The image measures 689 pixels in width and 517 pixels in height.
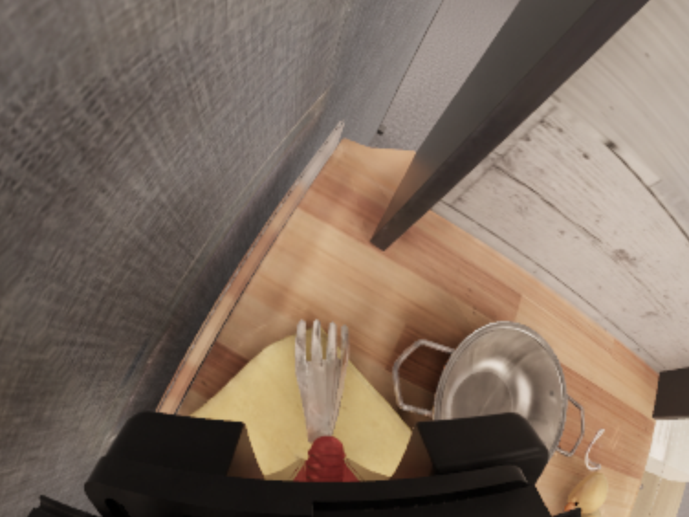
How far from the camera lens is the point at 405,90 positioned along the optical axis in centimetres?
112.1

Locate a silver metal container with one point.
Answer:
[532,380]

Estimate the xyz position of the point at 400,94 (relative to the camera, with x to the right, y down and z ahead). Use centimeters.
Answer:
(19.3, -57.3, 110.7)

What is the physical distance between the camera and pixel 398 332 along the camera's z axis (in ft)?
0.644

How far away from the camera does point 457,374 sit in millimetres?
191

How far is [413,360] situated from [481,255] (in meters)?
0.089

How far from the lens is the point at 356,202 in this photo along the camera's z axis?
0.717 ft

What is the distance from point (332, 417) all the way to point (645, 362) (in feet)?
1.048

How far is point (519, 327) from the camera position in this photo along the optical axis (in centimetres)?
18.1

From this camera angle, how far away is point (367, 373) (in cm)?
18.5

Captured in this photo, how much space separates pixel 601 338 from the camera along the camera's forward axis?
233 millimetres

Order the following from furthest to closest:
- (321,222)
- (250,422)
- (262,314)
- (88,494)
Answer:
(321,222), (262,314), (250,422), (88,494)

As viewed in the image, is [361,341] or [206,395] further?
[361,341]

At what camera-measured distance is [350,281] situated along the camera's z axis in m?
0.200

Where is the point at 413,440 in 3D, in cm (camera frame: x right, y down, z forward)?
(1.1, 2.8, 4.8)

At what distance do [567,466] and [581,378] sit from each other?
70mm

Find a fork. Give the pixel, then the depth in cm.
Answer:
(317, 374), 15.6 cm

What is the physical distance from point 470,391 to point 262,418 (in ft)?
0.403
